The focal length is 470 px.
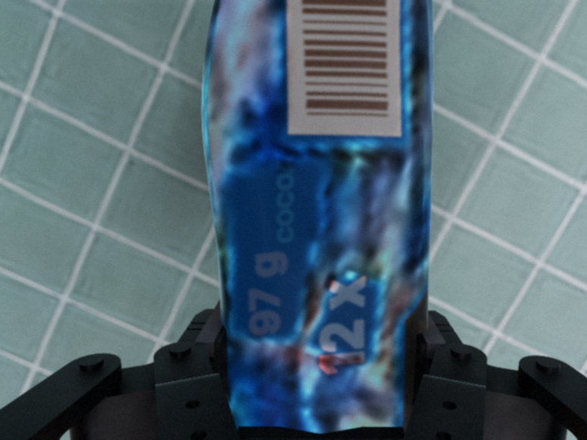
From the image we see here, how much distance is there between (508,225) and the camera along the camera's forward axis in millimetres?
207

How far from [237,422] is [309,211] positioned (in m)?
0.063

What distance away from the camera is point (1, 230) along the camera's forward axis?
0.722 ft

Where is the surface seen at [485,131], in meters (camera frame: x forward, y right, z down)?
(0.200, 0.085, -0.039)

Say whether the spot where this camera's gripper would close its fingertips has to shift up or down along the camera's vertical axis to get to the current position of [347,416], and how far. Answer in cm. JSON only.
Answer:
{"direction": "down", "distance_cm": 1.8}

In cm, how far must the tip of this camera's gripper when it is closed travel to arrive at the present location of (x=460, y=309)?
9.3

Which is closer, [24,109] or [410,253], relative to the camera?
[410,253]

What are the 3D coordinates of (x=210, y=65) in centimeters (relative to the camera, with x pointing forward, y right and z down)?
(11.2, -1.9, -3.7)

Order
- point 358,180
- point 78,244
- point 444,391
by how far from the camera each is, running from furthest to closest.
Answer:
1. point 78,244
2. point 358,180
3. point 444,391

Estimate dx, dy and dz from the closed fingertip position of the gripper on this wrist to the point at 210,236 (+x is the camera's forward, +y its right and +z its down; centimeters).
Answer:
(6.2, -4.6, -2.8)

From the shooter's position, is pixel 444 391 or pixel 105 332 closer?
pixel 444 391

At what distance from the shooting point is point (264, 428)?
0.289ft

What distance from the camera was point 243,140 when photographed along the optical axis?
0.370 feet

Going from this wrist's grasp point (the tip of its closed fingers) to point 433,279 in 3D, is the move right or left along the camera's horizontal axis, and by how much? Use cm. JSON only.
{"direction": "right", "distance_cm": 5.6}

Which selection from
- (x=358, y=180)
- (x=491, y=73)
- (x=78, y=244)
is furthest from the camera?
(x=78, y=244)

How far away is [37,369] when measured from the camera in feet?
0.760

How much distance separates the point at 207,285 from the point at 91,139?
0.082 meters

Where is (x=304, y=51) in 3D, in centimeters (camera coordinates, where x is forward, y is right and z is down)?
(10.8, 0.3, -3.9)

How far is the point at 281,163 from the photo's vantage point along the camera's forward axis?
0.113 meters

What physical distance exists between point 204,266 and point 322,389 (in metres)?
0.108

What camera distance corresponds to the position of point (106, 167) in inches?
8.37

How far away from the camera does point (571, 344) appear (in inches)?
8.48

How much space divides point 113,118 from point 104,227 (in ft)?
0.159

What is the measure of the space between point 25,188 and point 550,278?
9.52 inches

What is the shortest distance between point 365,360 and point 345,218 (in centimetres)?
3.9

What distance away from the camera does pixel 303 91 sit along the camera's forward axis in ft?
0.359

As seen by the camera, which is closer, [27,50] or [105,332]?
[27,50]
